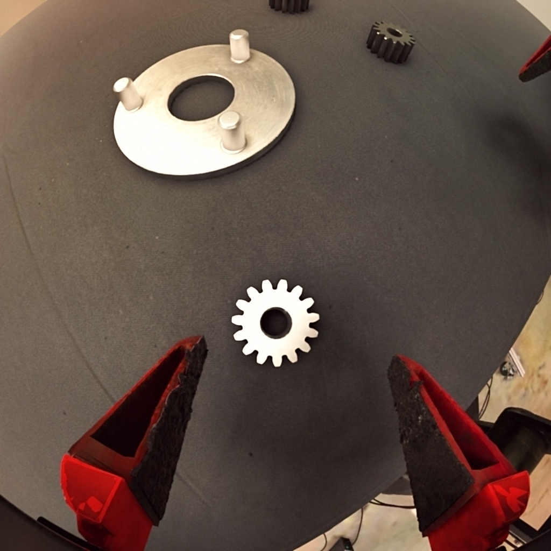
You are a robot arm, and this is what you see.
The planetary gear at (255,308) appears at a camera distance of 134 mm.
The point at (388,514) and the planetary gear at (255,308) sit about 1449 mm from each other.
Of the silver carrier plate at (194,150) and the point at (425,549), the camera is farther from the point at (425,549).
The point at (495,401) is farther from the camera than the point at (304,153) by 837 mm.
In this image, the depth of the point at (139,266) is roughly 160 mm.
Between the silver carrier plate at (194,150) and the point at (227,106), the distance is 49 mm.
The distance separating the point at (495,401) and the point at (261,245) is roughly 1533 mm.
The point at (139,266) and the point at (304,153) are 129 mm apart.
